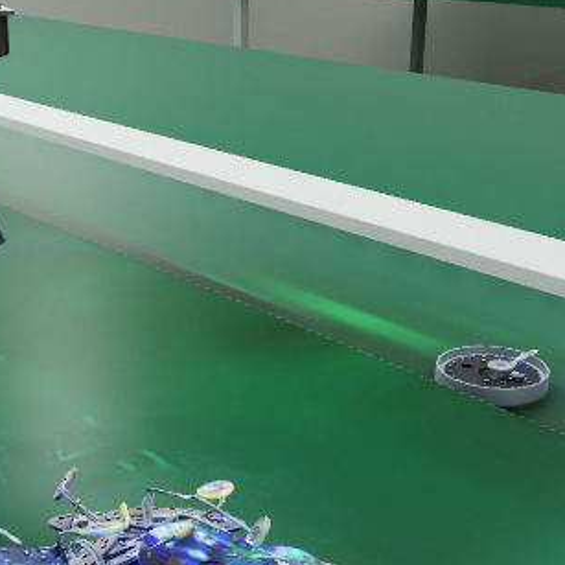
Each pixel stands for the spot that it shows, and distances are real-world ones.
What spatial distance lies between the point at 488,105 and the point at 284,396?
930 mm

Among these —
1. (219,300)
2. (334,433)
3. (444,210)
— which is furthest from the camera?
(444,210)

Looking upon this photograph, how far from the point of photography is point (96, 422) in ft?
1.89

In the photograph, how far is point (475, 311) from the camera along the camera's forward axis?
2.549ft

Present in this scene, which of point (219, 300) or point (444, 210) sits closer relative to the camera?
point (219, 300)

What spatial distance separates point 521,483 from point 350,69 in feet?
4.27

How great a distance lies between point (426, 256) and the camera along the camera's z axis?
894 mm

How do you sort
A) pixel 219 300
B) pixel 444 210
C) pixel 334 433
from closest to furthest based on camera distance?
pixel 334 433
pixel 219 300
pixel 444 210

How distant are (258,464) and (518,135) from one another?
83.5 centimetres

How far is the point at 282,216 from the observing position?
1.00 metres

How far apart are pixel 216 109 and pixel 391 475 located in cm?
96.6

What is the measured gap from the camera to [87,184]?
1106mm

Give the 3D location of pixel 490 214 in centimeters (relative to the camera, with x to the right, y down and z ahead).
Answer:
(17.8, -5.8, 96.9)

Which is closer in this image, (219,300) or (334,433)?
(334,433)

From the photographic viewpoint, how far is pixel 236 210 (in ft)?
3.34

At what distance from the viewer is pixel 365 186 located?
1.06 m

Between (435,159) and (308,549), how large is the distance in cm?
75.6

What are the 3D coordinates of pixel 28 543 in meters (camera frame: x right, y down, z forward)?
(-0.110, 0.113, 0.463)

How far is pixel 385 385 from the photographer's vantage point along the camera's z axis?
0.63 metres

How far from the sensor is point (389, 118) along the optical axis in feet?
4.51

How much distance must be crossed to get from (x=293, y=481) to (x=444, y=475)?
2.87 inches

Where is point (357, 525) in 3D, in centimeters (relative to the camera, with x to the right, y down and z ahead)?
(3.4, 10.8, 48.5)
